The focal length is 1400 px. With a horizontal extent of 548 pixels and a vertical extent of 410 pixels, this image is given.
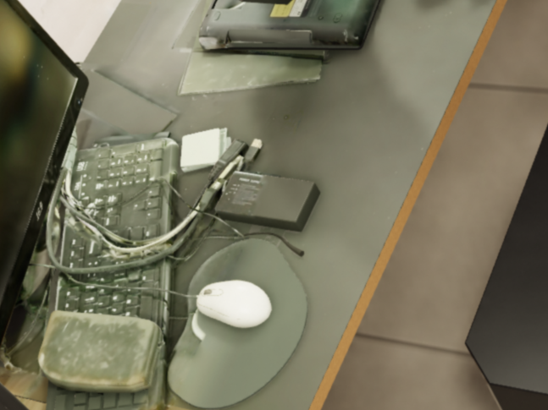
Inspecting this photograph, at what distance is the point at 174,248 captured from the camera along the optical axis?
1.79 meters

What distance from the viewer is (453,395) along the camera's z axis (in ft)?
7.92

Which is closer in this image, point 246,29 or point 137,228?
point 137,228

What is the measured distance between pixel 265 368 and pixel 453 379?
2.806 feet

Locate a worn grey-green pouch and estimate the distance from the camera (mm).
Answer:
(122, 354), 1683 mm

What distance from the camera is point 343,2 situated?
1.93 metres

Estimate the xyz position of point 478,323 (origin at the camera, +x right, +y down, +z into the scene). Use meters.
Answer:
(0.319, 0.185, 2.180)

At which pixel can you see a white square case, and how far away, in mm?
[197,149], 1899 mm

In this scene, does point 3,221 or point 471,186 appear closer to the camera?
point 3,221

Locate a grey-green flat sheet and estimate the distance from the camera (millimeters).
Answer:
(268,71), 1951 millimeters

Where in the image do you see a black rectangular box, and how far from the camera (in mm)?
(252, 205), 1784 mm

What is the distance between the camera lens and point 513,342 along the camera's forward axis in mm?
2135

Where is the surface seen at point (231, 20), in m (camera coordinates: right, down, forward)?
(-0.060, -0.261, 1.985)

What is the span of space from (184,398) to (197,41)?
0.60 m

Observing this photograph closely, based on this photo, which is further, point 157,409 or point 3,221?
point 3,221

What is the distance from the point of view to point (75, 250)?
184.4cm

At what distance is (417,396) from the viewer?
244.1cm

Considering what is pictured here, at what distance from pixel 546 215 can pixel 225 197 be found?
2.196ft

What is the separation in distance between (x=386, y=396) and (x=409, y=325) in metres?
0.15

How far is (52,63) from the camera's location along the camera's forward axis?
193.8cm

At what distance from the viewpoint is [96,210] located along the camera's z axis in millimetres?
1878

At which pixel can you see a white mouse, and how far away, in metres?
(247, 301), 1.683 metres
